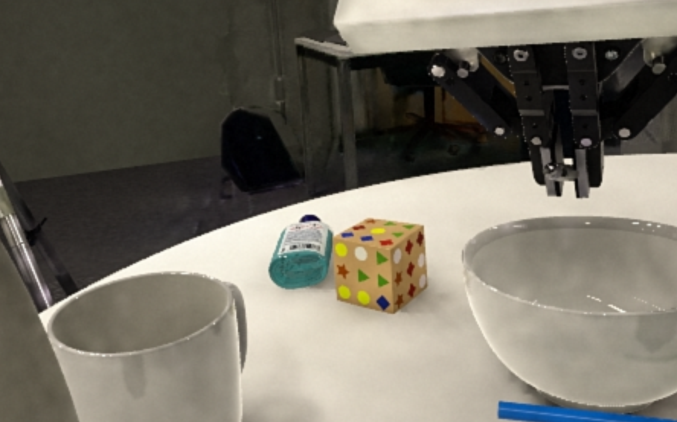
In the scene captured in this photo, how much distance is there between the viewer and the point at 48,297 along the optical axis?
2.899 feet

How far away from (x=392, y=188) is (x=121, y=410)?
0.575 m

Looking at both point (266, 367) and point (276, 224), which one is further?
point (276, 224)

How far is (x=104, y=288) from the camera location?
399 mm

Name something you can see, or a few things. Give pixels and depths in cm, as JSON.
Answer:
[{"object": "teal sanitizer bottle", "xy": [305, 264], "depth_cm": 60.6}, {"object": "patterned cube", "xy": [366, 259], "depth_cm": 55.7}, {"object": "translucent bowl", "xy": [662, 319], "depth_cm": 36.1}]

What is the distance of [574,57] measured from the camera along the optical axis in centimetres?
32.7

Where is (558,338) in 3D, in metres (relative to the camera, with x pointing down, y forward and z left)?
(0.064, 0.377, -0.111)

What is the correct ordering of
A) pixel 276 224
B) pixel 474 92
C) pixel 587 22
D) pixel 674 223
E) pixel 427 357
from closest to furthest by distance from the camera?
pixel 587 22, pixel 474 92, pixel 427 357, pixel 674 223, pixel 276 224

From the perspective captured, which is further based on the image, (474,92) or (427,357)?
(427,357)

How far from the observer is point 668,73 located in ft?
1.070

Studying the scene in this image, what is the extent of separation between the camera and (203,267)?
67.7 cm

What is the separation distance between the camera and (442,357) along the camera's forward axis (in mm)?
494

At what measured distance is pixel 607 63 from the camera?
0.333 m

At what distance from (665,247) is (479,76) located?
190 mm

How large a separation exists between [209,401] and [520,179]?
23.66 inches

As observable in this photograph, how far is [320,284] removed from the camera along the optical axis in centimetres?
62.2

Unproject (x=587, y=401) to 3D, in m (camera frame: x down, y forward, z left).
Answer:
(0.101, 0.401, -0.133)

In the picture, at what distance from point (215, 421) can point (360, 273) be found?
0.739 feet
